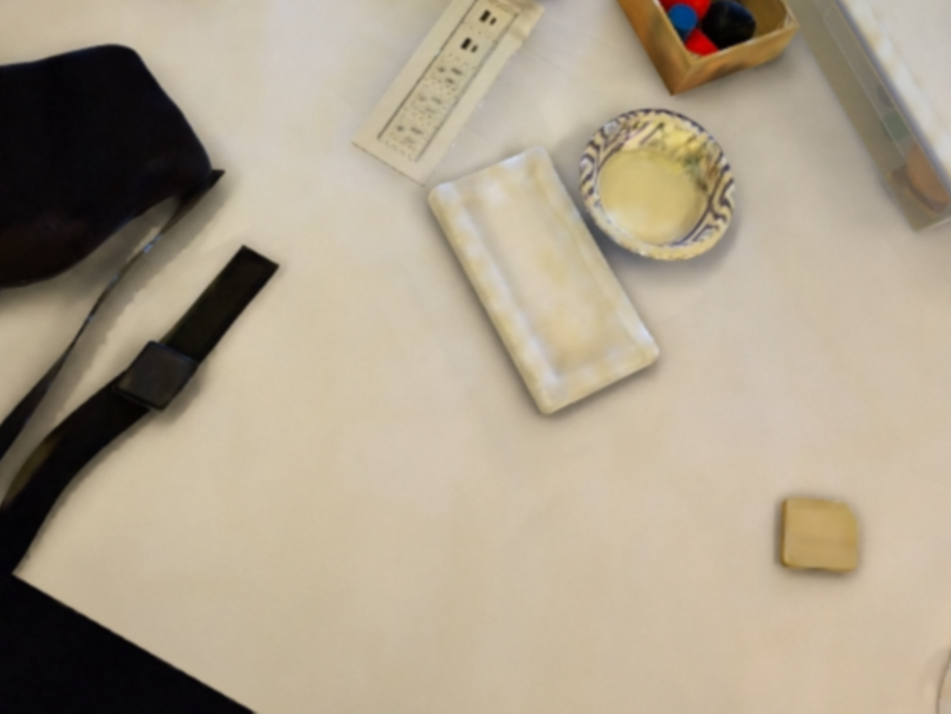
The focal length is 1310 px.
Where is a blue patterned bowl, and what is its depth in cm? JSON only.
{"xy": [649, 187], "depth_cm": 125.1}
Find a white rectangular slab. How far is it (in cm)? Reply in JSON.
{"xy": [503, 247], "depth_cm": 117.3}
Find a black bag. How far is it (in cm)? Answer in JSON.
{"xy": [86, 130], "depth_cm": 109.5}
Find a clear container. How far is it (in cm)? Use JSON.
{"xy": [909, 170], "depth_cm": 125.8}
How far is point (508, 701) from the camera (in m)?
1.043
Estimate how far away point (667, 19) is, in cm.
125.8
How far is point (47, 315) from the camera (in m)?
1.080
